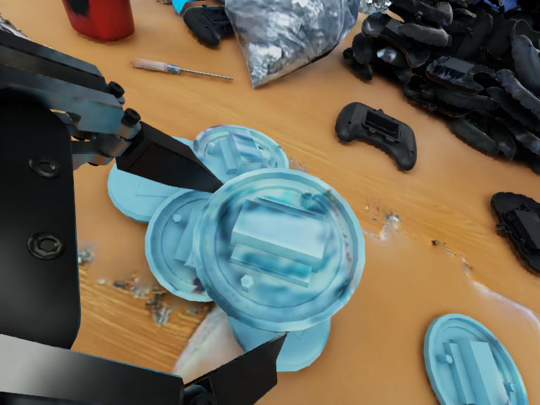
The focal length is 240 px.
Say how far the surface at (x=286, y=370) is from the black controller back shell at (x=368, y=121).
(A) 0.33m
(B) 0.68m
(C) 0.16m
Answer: (A)
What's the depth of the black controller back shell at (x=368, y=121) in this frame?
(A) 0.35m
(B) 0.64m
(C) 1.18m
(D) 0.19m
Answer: (A)
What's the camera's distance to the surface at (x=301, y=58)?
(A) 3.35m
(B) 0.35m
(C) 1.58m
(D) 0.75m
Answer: (B)
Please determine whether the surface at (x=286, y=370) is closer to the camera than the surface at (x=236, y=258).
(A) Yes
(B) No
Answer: (B)
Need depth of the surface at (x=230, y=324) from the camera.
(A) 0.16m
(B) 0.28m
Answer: (A)
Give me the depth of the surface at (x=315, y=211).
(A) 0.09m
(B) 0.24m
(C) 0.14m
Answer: (C)
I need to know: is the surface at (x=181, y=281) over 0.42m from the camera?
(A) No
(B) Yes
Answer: (A)
